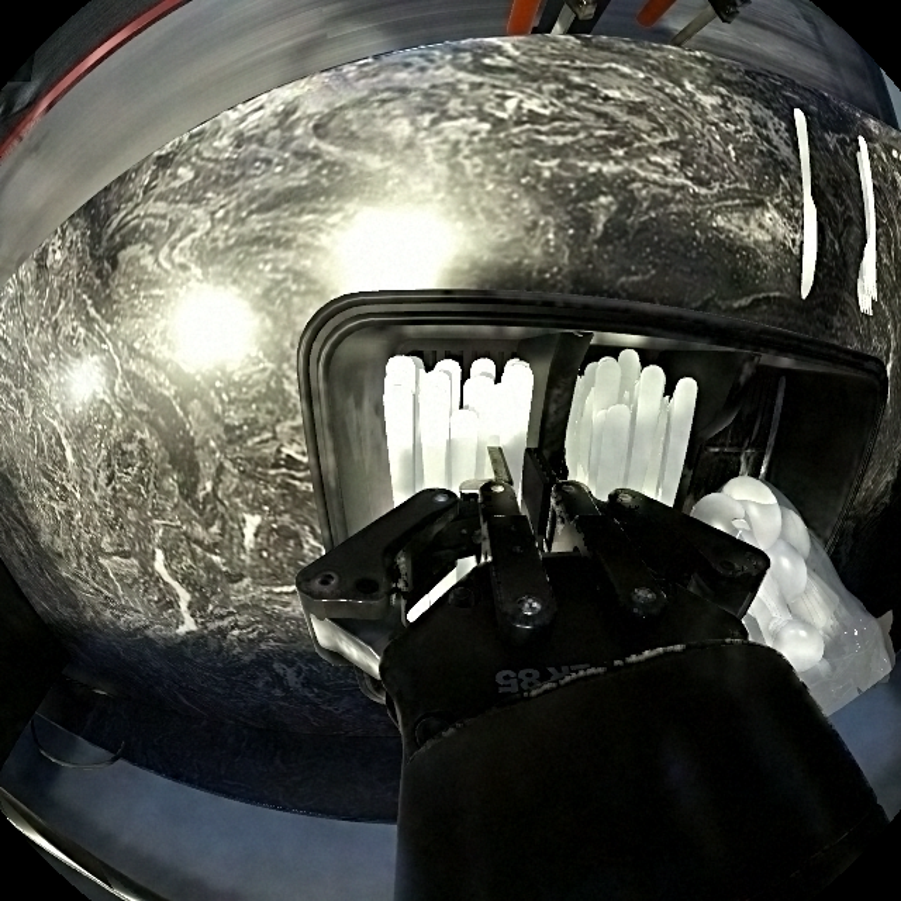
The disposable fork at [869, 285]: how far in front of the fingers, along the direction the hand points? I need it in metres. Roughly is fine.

It's 0.04 metres.

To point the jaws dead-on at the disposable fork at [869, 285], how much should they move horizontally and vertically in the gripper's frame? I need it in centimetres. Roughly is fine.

Go 30 centimetres to the right and 13 centimetres up.

